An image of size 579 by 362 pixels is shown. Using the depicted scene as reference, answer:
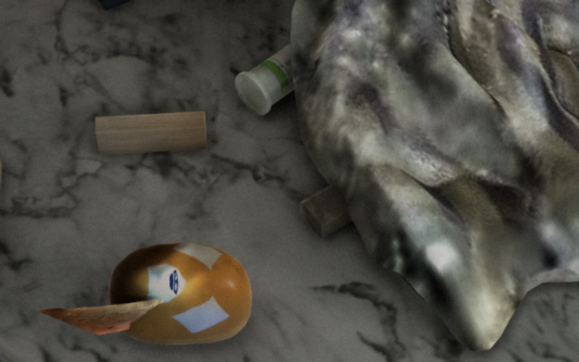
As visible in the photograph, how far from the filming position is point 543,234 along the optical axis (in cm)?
102.3

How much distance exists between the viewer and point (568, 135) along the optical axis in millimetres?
1054

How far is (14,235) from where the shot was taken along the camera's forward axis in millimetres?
1046

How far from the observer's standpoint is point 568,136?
1053mm

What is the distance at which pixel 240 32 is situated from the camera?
3.791ft

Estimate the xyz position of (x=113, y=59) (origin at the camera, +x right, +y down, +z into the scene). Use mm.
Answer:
(-129, -90, 1140)

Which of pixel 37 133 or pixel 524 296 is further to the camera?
pixel 37 133

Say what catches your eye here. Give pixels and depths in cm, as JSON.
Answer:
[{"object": "wooden block", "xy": [335, 213], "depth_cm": 103.7}]

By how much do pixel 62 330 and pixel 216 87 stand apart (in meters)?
0.23

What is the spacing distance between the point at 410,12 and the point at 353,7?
40 millimetres

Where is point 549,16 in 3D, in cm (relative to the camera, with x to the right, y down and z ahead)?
(19.1, -12.1, 114.3)

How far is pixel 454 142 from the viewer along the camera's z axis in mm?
1050

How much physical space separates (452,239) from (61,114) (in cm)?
30.6

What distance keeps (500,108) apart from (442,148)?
4.9cm

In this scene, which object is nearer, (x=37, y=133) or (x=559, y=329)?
(x=559, y=329)

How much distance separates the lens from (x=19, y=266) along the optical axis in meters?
1.03

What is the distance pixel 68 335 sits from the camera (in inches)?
39.31
